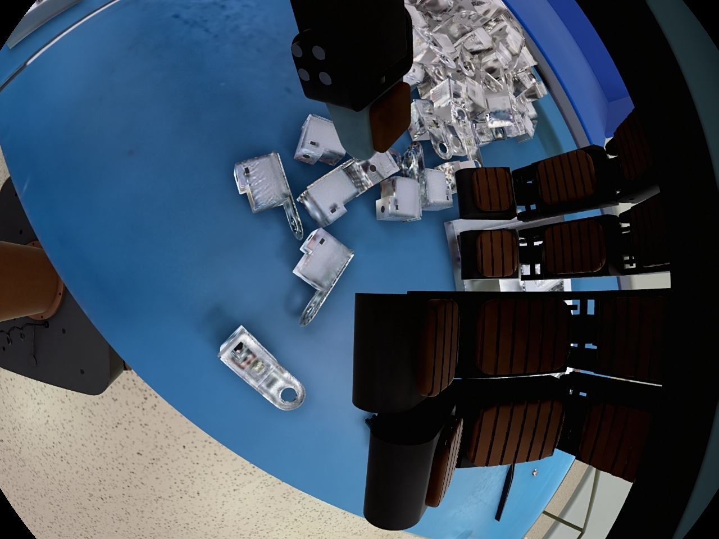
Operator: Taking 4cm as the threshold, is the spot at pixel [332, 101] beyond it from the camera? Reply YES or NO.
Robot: YES
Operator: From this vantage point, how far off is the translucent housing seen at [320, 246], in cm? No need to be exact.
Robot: 14cm
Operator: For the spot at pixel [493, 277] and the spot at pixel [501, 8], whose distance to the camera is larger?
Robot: the spot at pixel [501, 8]
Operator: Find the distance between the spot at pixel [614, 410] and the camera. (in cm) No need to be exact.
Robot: 4cm
